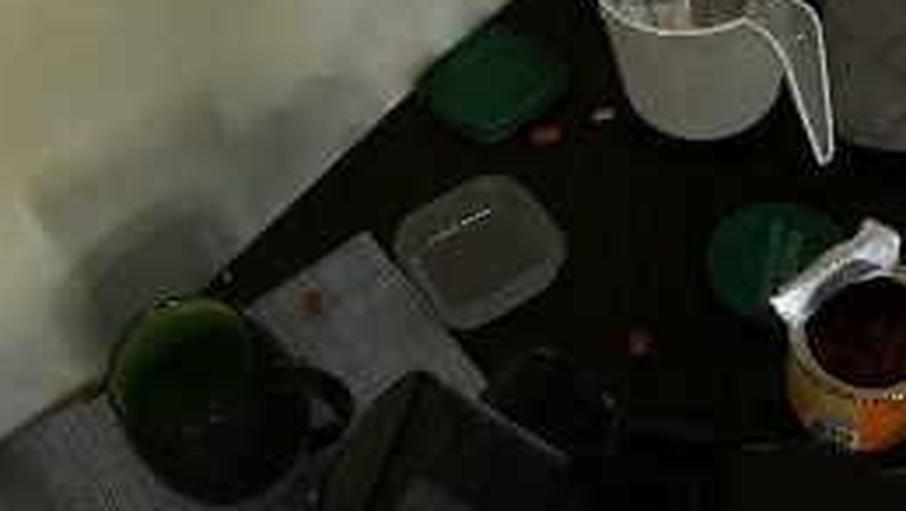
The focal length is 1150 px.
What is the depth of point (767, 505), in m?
0.296
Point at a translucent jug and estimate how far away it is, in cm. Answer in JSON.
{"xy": [704, 82], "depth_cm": 65.6}
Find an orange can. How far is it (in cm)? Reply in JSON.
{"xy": [841, 274], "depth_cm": 57.0}
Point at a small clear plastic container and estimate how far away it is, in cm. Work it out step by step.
Position in the image: (473, 250)
Edge pixels: (412, 290), (545, 210)
Span in the image = sqrt((545 - 412)**2 + (290 - 210)**2) = 155 px
Real span ~ 9.2 cm
Distance from the camera = focal length * real span / span in the image = 1150 * 9.2 / 155 = 68.3 cm
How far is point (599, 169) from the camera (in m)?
0.731
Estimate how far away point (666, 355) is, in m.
0.646
